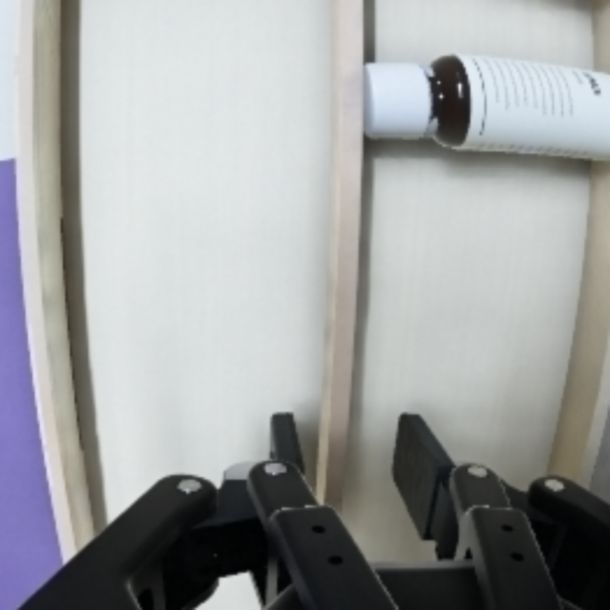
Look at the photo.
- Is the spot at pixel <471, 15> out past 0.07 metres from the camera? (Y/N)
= Y
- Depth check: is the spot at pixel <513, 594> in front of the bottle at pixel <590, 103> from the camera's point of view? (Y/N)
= Y
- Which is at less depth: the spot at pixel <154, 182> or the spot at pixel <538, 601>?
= spot at pixel <538, 601>
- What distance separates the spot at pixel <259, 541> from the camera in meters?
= 0.115
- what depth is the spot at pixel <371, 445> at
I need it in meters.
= 0.191
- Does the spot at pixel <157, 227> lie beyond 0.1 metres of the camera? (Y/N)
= Y
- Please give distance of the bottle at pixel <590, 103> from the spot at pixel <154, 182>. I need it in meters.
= 0.126
